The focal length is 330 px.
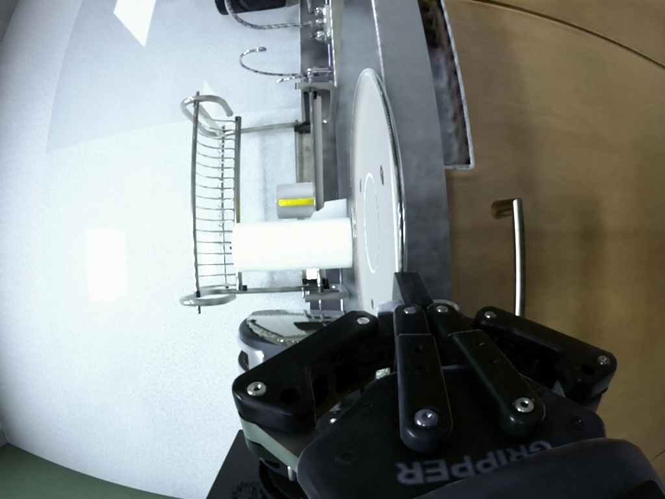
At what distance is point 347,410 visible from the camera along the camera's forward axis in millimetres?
79

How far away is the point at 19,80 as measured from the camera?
0.91 meters

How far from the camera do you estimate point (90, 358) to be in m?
0.94

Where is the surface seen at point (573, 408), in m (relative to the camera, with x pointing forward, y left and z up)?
(0.067, -0.067, -0.044)

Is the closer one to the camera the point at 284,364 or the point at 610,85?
the point at 284,364

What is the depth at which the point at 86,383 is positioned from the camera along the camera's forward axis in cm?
93.8

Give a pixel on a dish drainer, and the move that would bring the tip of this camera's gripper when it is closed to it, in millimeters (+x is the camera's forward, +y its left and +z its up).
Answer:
[312,136], offset (475, 77, 249)

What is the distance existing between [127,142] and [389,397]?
1182mm

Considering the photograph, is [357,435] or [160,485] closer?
[357,435]

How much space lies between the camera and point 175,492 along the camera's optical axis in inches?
37.44

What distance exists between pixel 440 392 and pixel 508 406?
0.02m

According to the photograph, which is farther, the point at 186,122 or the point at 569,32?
the point at 186,122

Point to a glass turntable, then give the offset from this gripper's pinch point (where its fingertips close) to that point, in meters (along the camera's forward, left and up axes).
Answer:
[369, 145], offset (0.101, 0.006, 0.108)

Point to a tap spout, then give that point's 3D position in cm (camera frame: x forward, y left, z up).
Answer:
(273, 26), at (85.1, 18.3, 69.1)

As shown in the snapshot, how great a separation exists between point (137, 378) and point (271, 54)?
1.19 metres

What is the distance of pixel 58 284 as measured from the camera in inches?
36.67

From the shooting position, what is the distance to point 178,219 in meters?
0.94

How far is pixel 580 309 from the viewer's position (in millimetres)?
243

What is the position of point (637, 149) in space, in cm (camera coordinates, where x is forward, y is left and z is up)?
(24.3, -34.0, 11.2)

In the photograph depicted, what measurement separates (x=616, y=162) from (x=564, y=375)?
30.1cm

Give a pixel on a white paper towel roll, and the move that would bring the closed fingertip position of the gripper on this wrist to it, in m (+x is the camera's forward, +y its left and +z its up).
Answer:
(263, 243), offset (0.346, 0.145, 0.030)
